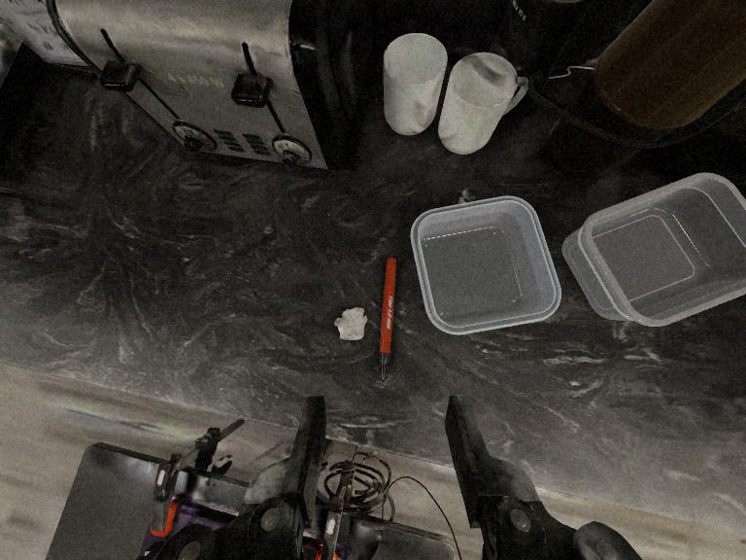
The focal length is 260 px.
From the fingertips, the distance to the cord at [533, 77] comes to 39.8 centimetres.
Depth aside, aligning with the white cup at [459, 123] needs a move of 10.4 centimetres right and 13.7 centimetres up.
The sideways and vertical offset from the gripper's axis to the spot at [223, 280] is 21.7 centimetres left and 5.8 centimetres down.
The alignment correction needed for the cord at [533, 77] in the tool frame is 18.5 centimetres right and 18.5 centimetres up.
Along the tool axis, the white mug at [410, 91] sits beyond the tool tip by 30.5 centimetres.
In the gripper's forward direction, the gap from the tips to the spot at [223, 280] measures 25.0 centimetres.
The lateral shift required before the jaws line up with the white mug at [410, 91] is 4.0 centimetres right.
